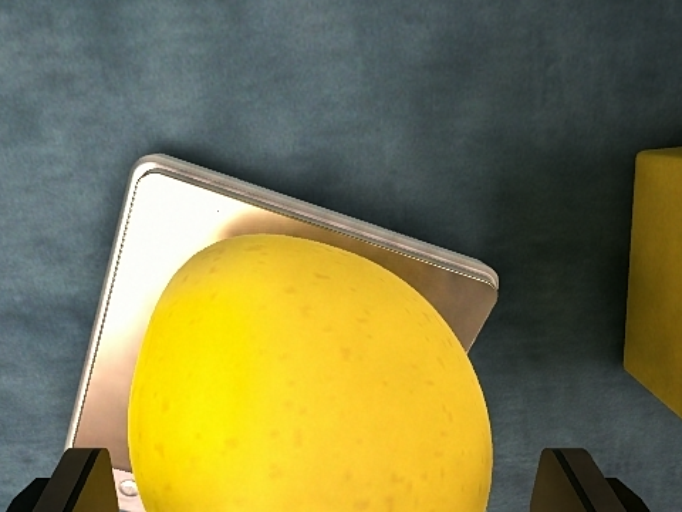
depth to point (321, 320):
9.9 centimetres.
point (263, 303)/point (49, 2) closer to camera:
Point (263, 303).
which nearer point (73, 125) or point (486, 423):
Point (486, 423).
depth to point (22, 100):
14.2 centimetres.
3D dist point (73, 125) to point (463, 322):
11.8 centimetres.
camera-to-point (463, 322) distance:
15.8 centimetres.
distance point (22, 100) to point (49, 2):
2.6 centimetres.
